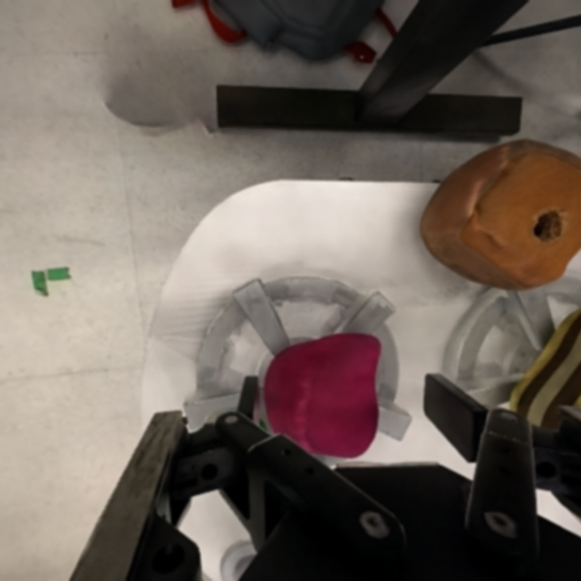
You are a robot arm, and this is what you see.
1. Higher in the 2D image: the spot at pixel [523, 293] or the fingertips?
The spot at pixel [523, 293]
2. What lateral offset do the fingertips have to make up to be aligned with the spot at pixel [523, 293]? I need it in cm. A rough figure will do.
Right by 12 centimetres
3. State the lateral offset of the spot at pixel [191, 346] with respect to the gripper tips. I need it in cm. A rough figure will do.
Left by 9 centimetres
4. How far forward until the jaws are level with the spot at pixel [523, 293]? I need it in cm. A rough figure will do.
3 centimetres
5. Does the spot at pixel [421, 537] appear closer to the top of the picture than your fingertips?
No
